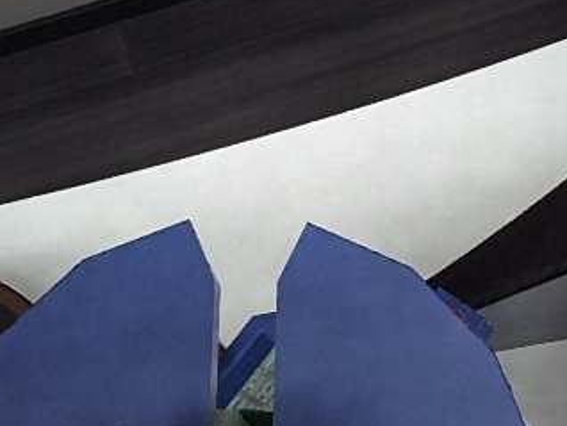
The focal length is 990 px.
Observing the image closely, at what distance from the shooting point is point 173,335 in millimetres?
120

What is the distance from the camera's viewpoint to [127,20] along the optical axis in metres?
1.066

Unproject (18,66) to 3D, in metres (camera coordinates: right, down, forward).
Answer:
(-0.285, -0.157, 1.061)

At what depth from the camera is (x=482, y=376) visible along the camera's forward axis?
119 millimetres

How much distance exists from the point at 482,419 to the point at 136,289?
0.145 ft

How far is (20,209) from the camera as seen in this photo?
0.361 meters

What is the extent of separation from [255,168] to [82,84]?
735 mm

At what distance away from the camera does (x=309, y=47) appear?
1056 mm

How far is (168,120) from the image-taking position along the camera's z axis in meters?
1.047

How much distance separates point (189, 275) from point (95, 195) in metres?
0.246

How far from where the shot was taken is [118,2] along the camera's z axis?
1.015 m

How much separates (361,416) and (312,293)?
0.016m

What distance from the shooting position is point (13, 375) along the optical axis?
0.394 ft

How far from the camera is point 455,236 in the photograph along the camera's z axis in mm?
355

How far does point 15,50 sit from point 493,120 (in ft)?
2.607

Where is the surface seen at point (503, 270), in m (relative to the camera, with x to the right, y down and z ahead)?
(0.047, 0.012, 0.212)

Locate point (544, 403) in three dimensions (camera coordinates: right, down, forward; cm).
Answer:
(9.0, 6.6, 34.5)
